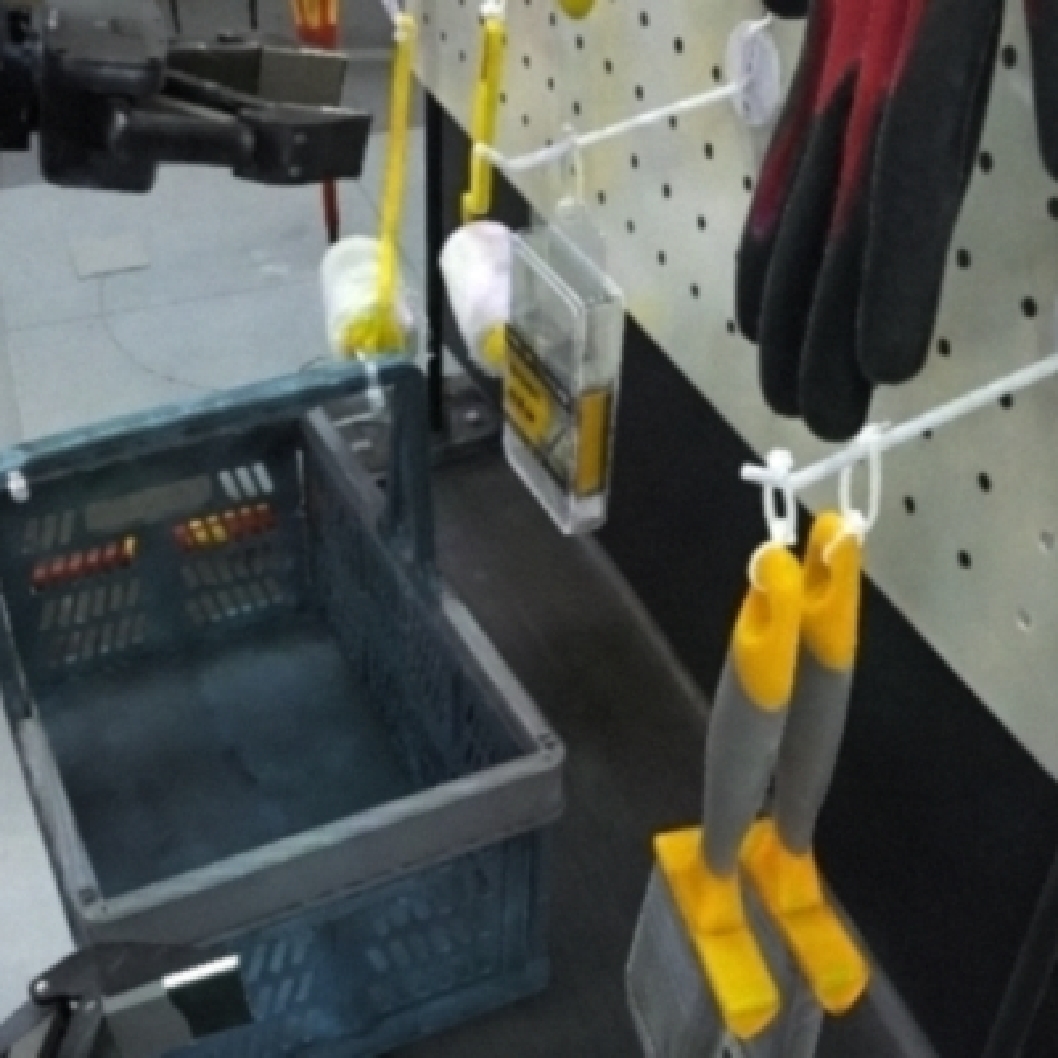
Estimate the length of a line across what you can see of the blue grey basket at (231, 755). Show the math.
Actual span ≈ 20.2 cm
Edges: (31, 800), (502, 657)
Span in pixels = √((502 − 31)² + (800 − 657)²) = 492 px
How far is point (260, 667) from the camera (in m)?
0.860
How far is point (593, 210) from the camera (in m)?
0.661
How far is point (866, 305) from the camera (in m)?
0.278
